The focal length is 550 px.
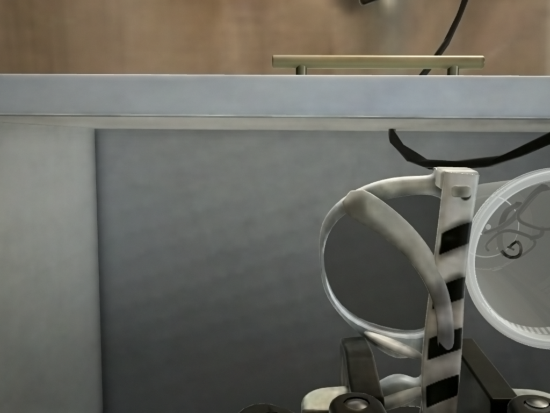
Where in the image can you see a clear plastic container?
[484, 194]

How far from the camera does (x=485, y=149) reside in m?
0.48

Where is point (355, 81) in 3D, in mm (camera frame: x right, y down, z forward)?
(33, -51, 225)

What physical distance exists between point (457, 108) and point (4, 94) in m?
0.19

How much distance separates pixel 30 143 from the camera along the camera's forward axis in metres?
0.38

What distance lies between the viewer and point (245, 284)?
1.646ft

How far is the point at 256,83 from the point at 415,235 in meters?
0.12

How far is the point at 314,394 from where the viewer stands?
132mm

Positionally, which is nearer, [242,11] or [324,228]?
[324,228]

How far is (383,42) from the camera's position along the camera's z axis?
0.59m

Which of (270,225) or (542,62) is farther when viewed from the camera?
(542,62)

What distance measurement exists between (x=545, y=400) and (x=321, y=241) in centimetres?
6.3

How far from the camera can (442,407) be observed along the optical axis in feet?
0.44

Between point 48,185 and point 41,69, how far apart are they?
0.26 meters

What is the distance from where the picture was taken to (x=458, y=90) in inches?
8.79

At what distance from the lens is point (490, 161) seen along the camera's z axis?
27.8cm

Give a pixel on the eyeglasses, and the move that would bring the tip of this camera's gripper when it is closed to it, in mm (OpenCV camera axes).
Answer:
(411, 300), offset (0, -21, -6)

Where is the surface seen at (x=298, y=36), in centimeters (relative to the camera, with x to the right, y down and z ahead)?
(2.5, -18.5, 59.4)

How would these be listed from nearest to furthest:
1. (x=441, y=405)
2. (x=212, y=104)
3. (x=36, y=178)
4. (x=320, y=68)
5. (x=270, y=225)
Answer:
(x=441, y=405) < (x=212, y=104) < (x=320, y=68) < (x=36, y=178) < (x=270, y=225)
